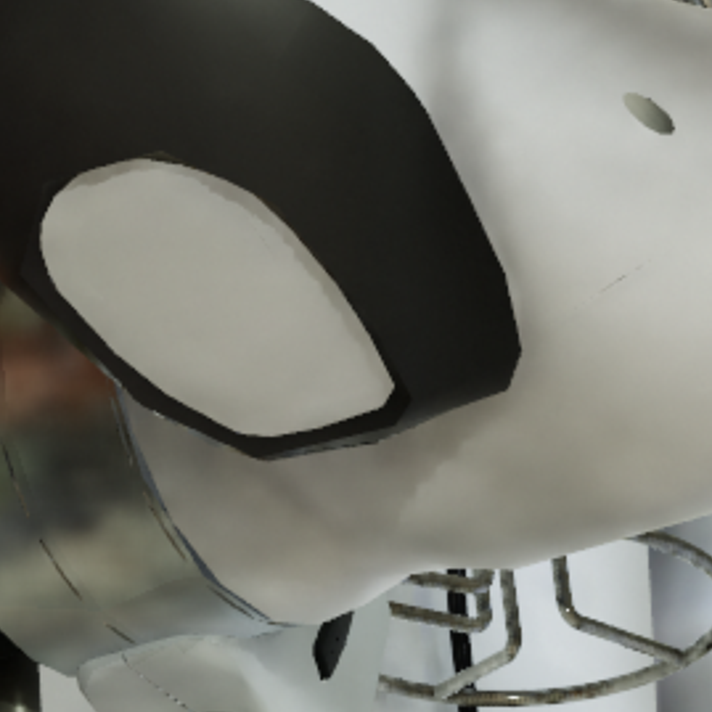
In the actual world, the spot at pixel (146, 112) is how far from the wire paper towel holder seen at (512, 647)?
about 75.3 centimetres
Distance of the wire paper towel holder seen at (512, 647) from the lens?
about 160.9 centimetres
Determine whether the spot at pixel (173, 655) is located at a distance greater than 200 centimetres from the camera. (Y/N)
N
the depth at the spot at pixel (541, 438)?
about 93.5 centimetres
